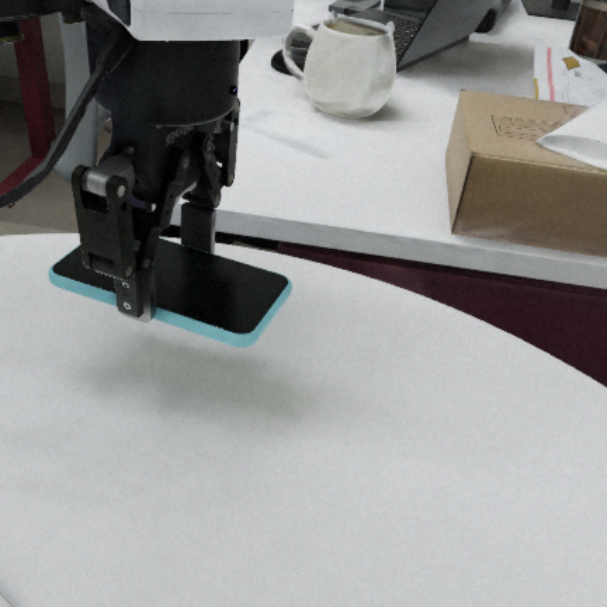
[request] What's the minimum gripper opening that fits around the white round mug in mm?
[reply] Somewhere near 156 millimeters.
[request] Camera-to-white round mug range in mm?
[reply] I'd say 800 millimeters.
